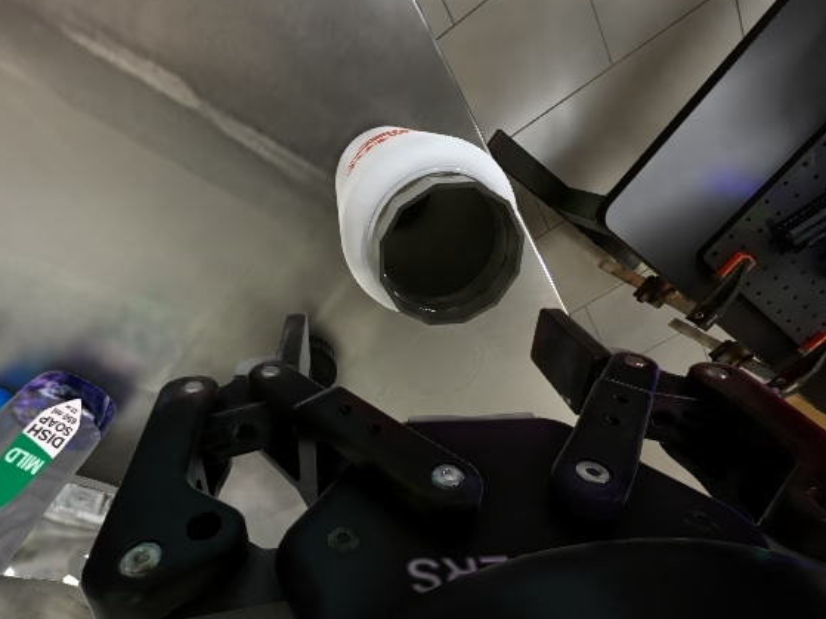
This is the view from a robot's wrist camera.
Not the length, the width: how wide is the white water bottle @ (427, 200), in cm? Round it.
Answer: 8 cm
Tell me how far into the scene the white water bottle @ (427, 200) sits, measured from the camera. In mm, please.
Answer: 387 mm
